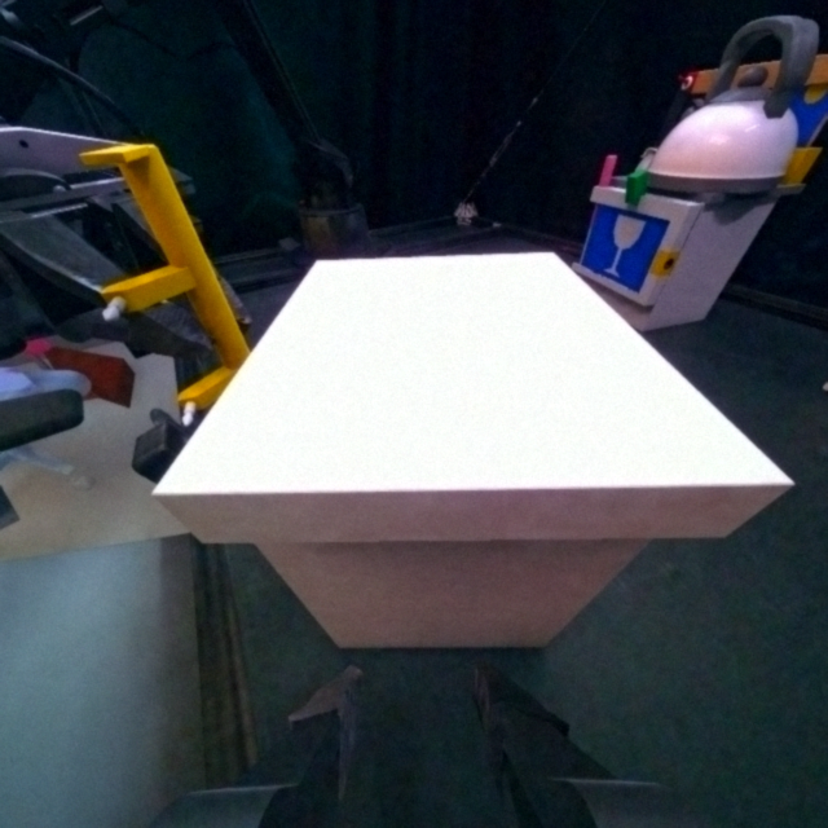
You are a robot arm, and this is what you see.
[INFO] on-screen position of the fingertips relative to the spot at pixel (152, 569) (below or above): below
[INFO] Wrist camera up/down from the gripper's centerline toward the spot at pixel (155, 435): up
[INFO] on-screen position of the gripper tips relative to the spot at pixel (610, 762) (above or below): above
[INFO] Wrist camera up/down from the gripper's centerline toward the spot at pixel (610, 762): down
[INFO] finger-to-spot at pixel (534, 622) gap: 2.4 inches
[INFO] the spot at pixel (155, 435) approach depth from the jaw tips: 4.3 inches
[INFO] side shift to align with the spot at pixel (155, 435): left 7.8 inches
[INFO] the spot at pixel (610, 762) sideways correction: right 3.5 inches
